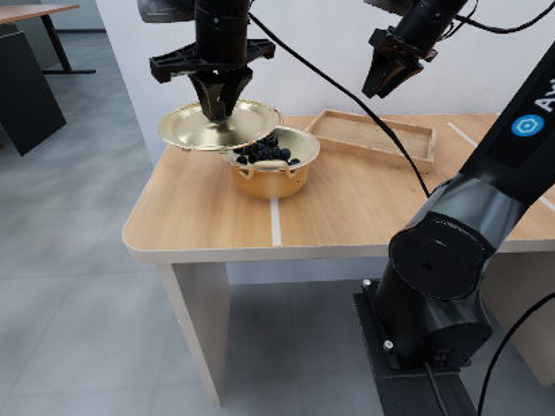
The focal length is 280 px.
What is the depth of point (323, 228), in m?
0.414
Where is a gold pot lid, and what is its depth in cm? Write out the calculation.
Pixel: (241, 124)
Edge pixels: (157, 126), (275, 126)
Apparent size = 275 − 157 = 118 px
True size ≈ 16.6 cm
Distance = focal length × true size / apparent size = 280 × 16.6 / 118 = 39.4 cm
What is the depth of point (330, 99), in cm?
71.6
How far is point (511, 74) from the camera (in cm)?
69.5
